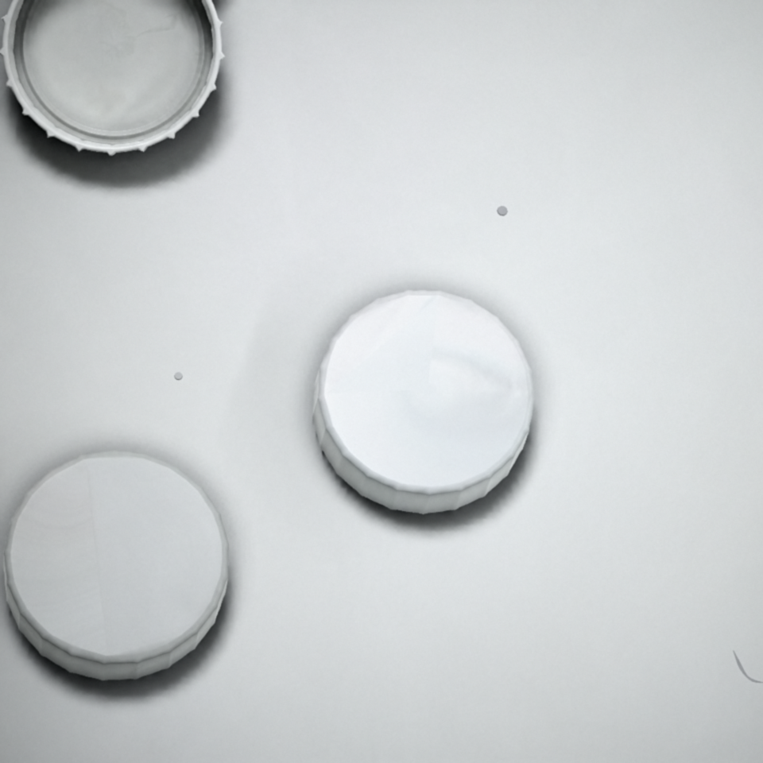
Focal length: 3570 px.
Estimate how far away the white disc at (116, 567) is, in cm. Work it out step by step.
True size ~ 4.1 cm
Edges: (116, 449), (116, 679)
Size in the image = 679 - 449 = 230 px
Distance from the camera = focal length * true size / size in the image = 3570 * 4.1 / 230 = 63.6 cm
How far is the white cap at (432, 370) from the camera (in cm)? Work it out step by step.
True size ~ 4.1 cm
Edges: (391, 509), (455, 295)
Size in the image = sqrt((455 - 391)**2 + (509 - 295)**2) = 223 px
Distance from the camera = focal length * true size / size in the image = 3570 * 4.1 / 223 = 65.6 cm
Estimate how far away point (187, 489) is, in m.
0.633
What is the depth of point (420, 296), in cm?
65.1
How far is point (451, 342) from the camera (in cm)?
64.9
